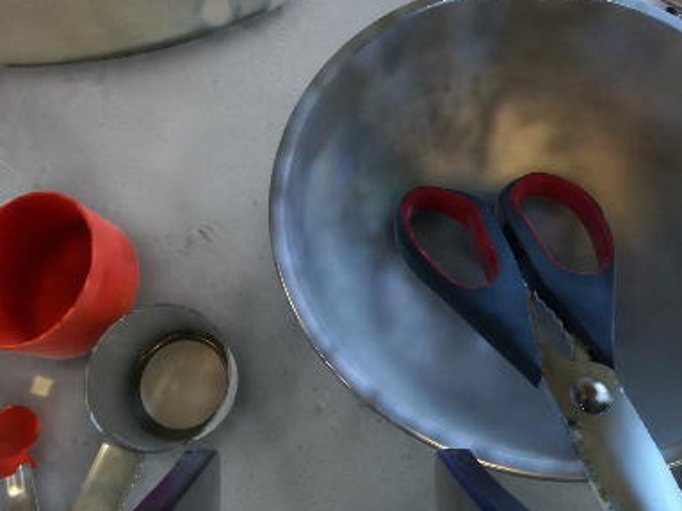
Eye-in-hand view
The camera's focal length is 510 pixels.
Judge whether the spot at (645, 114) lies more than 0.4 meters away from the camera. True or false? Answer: False.
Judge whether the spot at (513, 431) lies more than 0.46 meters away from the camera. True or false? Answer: False.
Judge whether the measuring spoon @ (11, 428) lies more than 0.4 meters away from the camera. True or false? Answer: False.
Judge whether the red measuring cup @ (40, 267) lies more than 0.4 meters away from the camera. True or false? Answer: False.
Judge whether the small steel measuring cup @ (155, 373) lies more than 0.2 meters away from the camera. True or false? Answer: True.
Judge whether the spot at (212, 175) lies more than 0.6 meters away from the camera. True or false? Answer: False.
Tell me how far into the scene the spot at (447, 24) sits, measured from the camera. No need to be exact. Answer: 0.23 meters.
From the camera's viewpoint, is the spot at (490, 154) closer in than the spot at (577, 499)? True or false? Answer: False.
